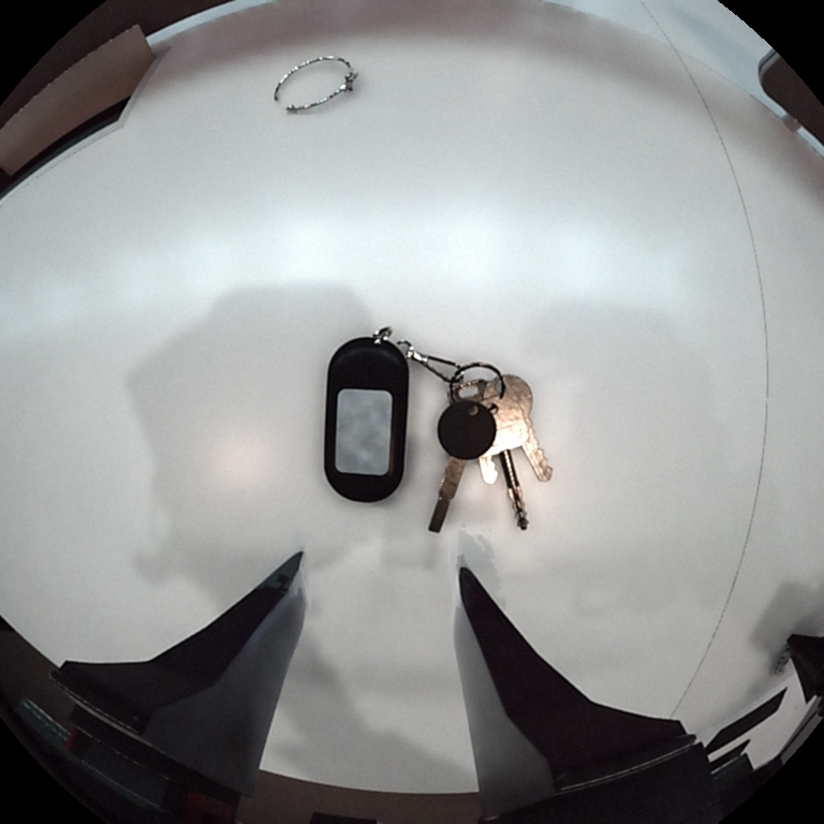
Looking through the wrist camera, the vertical separation between the gripper's forward line and the spot at (372,433) is 22 millimetres up.
Judging by eye, the spot at (311,422) is 161 millimetres from the camera.
The alignment correction needed for the spot at (311,422) in the tool frame is 38 millimetres left and 21 millimetres up.
Measured against the claw, the spot at (43,531) lies left.
